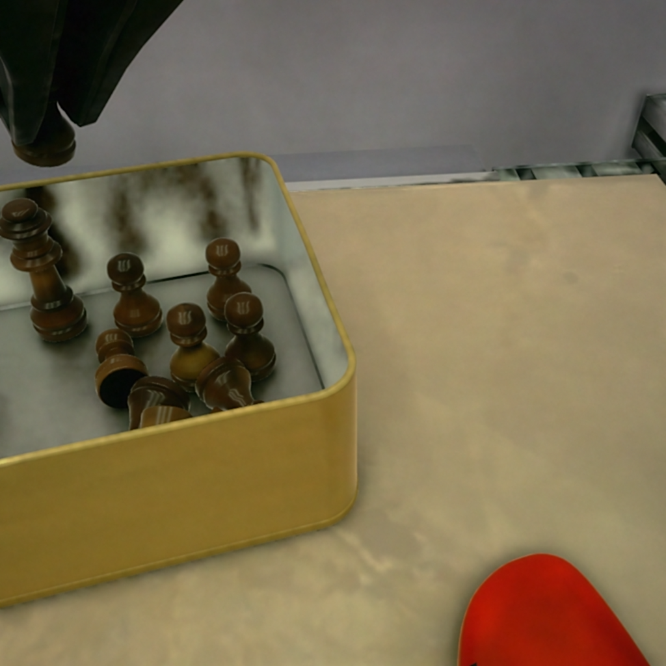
The brown chess queen at (64, 320) or the surface at (586, 239): which one is nearer the camera?
=> The brown chess queen at (64, 320).
Determine whether the brown chess pawn at (142, 317) is positioned at a distance of less than 0.1 m from the camera.
=> No.
which is nearer, the surface at (443, 120) or the surface at (665, 558)
=> The surface at (665, 558).
If I'm looking through this camera, how far away is the surface at (294, 475)?
=> 0.167 m.
Find the depth of the surface at (545, 276).
=> 0.263 m.
